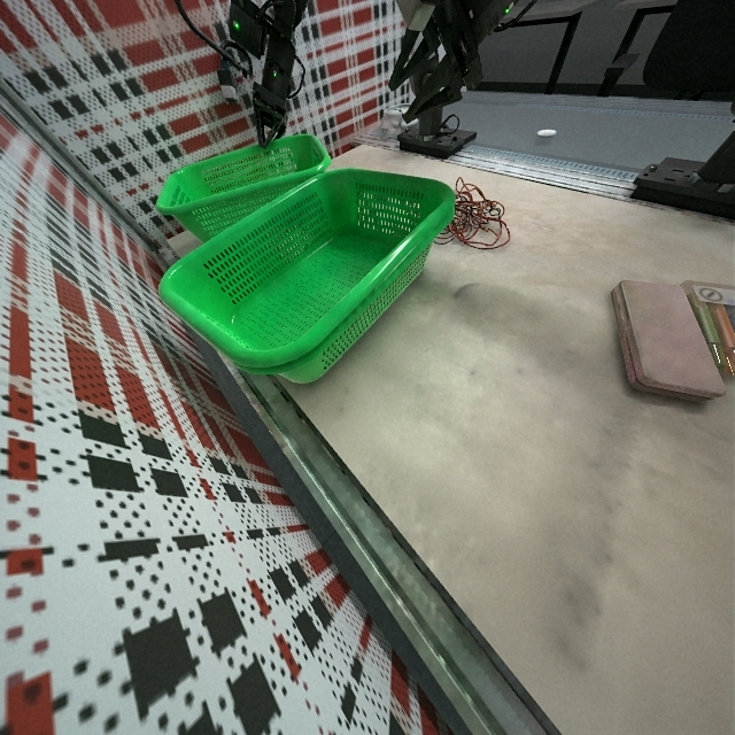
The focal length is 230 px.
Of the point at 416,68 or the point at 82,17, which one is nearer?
the point at 416,68

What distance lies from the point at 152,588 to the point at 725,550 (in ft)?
1.28

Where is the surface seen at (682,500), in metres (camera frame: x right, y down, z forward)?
(0.281, 0.118, 0.205)

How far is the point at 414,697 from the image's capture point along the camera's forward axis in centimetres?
19.2

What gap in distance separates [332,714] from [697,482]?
13.40 inches

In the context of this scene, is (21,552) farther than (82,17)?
No

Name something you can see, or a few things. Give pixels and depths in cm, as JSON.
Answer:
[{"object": "green basket", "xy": [310, 308], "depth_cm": 37.0}, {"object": "pink case", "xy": [665, 337], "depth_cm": 26.6}]

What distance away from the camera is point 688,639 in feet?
0.54

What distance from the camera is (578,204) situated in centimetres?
45.1

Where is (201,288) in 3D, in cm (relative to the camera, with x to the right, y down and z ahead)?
(-24.0, -11.4, 33.3)

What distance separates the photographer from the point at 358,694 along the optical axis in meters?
0.14

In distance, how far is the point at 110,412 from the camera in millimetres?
142

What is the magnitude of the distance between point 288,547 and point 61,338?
0.764 feet

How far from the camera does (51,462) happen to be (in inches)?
3.65

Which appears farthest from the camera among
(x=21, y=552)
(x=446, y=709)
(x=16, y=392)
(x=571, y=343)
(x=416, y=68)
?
(x=446, y=709)

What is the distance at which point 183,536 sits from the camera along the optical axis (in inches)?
4.76

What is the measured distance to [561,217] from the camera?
0.44 metres

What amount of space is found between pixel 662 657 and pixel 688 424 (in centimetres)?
20.3
